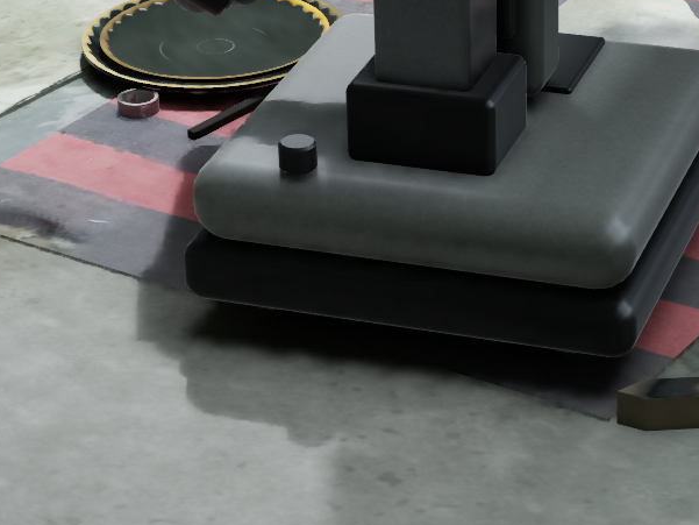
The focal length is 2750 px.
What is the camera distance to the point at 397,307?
2.818m

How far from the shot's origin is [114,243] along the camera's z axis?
3128 millimetres

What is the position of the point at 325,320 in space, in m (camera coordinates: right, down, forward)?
(-0.026, 0.062, 2.948)

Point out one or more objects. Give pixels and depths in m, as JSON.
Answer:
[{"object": "brown bar", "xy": [661, 395], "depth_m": 2.724}, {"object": "thin black bar", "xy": [258, 99], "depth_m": 3.443}]

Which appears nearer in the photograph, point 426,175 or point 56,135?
point 426,175

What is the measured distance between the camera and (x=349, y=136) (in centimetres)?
283.6

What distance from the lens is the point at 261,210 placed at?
2830 millimetres

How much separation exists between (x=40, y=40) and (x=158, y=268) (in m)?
0.685

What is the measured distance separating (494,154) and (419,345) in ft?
0.771

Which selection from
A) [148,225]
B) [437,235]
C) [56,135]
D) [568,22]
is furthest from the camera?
[568,22]

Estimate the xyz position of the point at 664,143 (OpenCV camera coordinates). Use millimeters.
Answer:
(329, -124, 2879)

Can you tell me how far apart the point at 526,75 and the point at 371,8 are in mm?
844

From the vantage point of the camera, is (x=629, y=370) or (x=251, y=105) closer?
(x=629, y=370)

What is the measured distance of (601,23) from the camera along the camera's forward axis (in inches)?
143.36

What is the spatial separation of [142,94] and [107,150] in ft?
0.464

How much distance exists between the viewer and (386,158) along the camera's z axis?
9.286 feet

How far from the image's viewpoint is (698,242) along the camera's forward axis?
3088mm

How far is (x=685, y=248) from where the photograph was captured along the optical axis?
3076 millimetres
